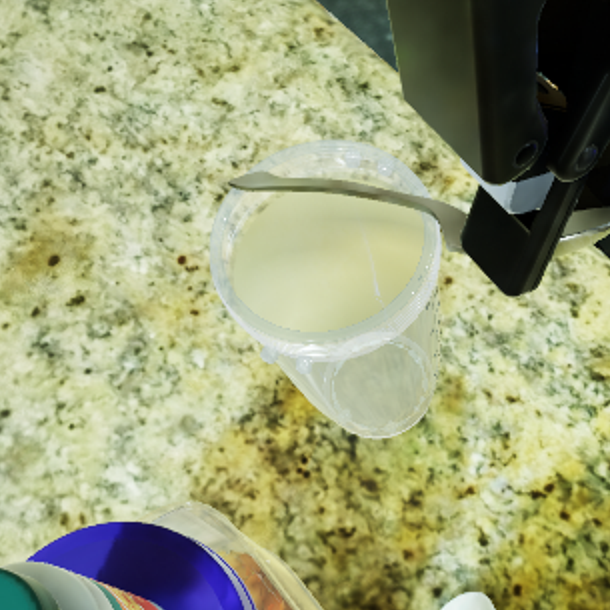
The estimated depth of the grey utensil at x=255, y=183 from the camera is thirteen inches.
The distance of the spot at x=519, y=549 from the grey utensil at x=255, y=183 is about eleven inches.
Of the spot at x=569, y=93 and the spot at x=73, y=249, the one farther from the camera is the spot at x=73, y=249.
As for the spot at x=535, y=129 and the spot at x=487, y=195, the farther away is the spot at x=487, y=195.
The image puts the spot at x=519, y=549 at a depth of twenty inches.
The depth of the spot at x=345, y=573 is twenty-one inches.
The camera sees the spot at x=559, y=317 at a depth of twenty-two inches.
